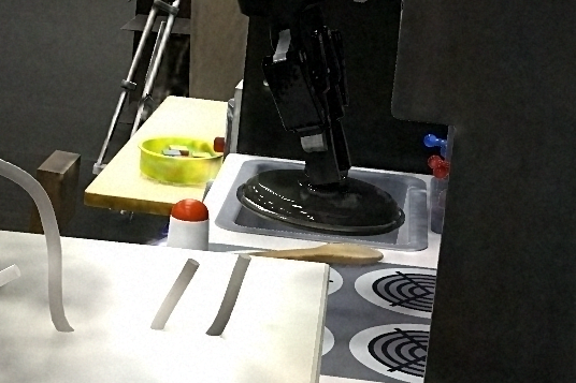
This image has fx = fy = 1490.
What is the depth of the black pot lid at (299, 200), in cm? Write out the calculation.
True size ~ 11.4 cm
Edges: (238, 200), (395, 200)
Apparent size = 395 - 238 = 157 px
Distance = focal length * true size / apparent size = 1490 * 11.4 / 157 = 108.2 cm
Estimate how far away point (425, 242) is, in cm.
128.8
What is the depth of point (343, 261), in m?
1.214
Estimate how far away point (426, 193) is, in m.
1.446
